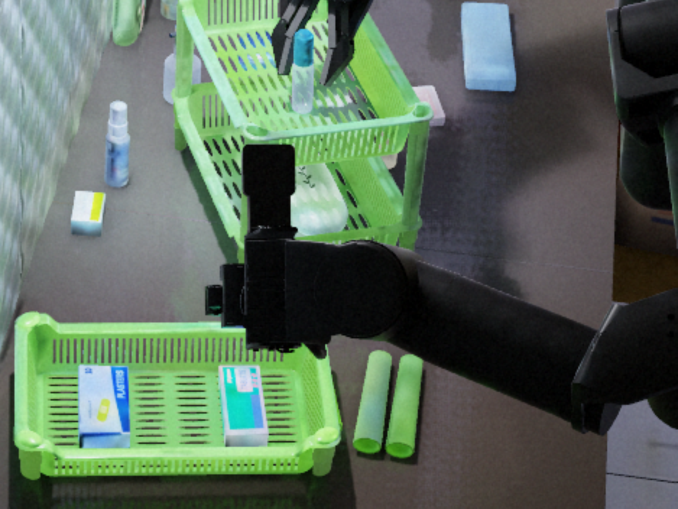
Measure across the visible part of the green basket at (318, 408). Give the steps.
Physical span ≈ 30.1 cm
Edges: (14, 396), (333, 396)
Apparent span = 333 − 14 = 319 px
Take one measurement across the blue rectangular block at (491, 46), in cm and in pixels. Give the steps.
Physical span ≈ 6.0 cm
Edges: (462, 48), (511, 45)
Apparent span = √((511 − 462)² + (48 − 45)²) = 49 px
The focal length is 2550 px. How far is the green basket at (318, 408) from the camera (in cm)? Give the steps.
Distance = focal length × physical span ÷ apparent span = 2550 × 30.1 ÷ 319 = 240.6 cm
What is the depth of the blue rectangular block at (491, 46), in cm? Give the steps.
Distance = focal length × physical span ÷ apparent span = 2550 × 6.0 ÷ 49 = 312.2 cm
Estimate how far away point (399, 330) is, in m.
2.033
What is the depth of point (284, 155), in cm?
217.6
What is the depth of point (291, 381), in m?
2.516
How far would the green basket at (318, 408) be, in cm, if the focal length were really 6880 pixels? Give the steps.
Distance = focal length × physical span ÷ apparent span = 6880 × 30.1 ÷ 319 = 649.2 cm
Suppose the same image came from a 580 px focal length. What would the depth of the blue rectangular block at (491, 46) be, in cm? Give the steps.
Distance = focal length × physical span ÷ apparent span = 580 × 6.0 ÷ 49 = 71.0 cm
